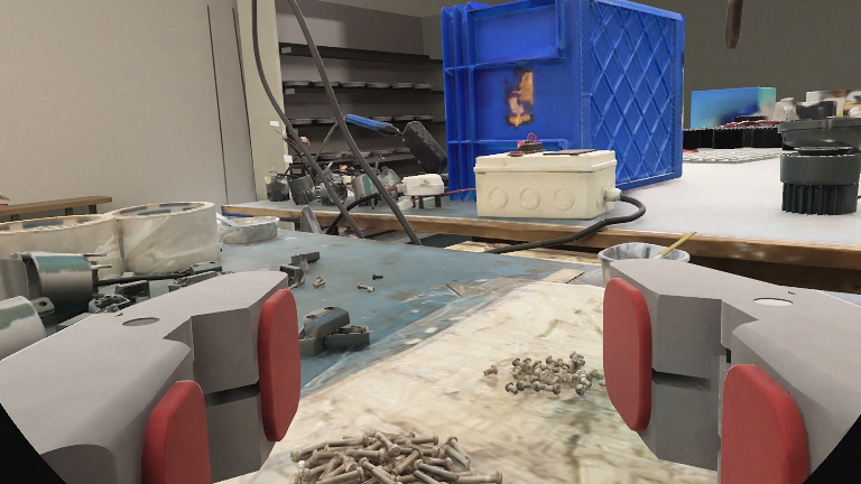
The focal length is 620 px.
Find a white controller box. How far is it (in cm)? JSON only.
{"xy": [525, 169], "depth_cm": 77.8}
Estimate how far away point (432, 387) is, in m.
0.272
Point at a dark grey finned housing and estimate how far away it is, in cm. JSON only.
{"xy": [818, 183], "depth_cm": 70.2}
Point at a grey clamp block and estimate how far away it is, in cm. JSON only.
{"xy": [326, 317], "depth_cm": 33.1}
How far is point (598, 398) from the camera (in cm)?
25.5
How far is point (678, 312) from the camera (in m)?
0.120
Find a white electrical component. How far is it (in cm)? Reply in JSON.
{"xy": [413, 184], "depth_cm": 91.8}
